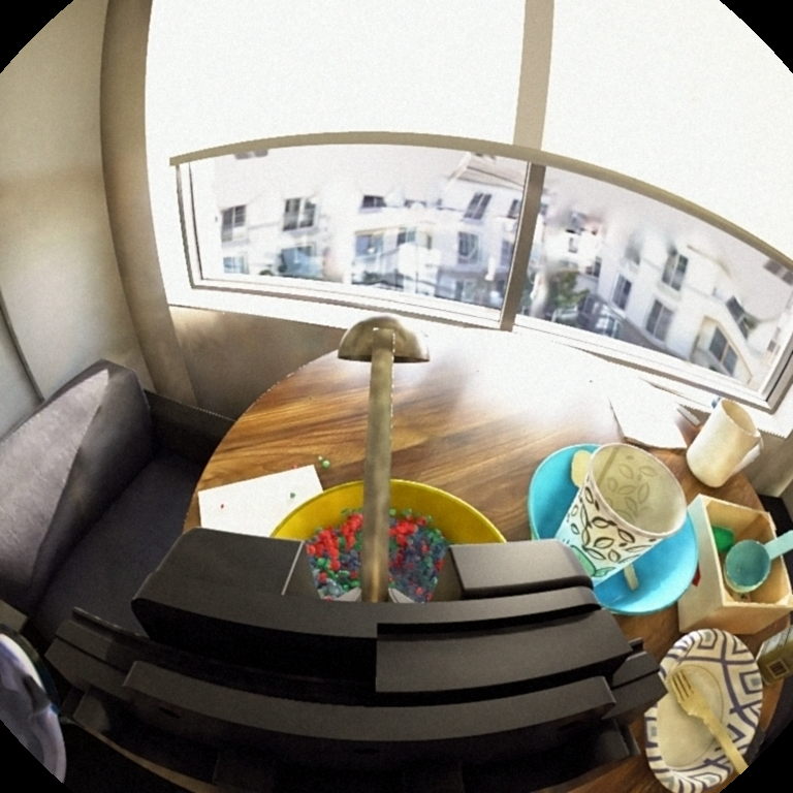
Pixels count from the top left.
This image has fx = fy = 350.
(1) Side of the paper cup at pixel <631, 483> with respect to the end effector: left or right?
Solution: Right, I think.
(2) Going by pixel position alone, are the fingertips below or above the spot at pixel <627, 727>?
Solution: The fingertips appear above the spot at pixel <627, 727> in the image.
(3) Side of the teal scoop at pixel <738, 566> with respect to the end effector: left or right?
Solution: Right, I think.
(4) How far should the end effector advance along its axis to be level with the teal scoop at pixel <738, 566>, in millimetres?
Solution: 43 mm ahead.
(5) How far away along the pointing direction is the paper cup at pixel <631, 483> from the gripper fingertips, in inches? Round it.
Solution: 4 in from the fingertips.
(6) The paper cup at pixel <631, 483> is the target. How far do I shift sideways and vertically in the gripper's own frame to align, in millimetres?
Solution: It's 210 mm to the right and 17 mm down.
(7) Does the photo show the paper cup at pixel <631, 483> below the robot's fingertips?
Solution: No.
